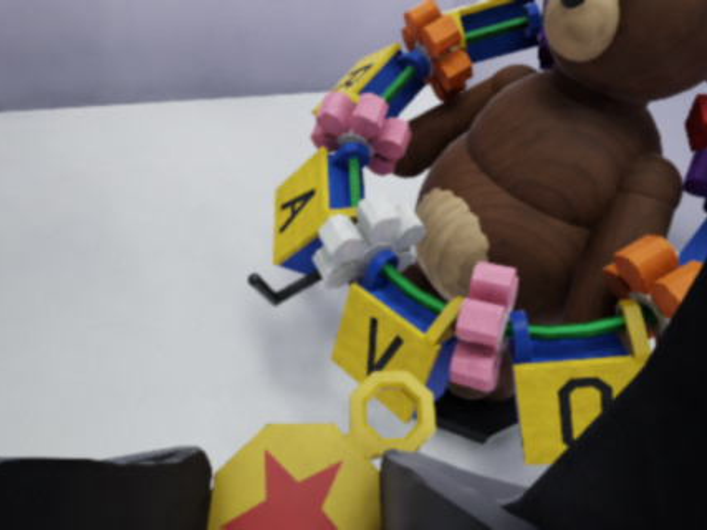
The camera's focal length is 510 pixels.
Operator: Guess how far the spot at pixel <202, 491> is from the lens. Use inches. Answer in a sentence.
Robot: It's about 4.1 inches away.
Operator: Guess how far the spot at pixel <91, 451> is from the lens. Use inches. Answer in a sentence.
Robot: It's about 8.8 inches away.
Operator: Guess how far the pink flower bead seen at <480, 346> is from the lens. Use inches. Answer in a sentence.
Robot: It's about 6.6 inches away.
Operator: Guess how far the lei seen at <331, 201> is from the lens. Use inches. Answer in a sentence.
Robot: It's about 8.7 inches away.
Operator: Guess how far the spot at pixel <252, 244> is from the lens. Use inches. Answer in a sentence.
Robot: It's about 13.5 inches away.
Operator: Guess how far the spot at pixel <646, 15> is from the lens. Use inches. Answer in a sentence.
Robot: It's about 6.1 inches away.
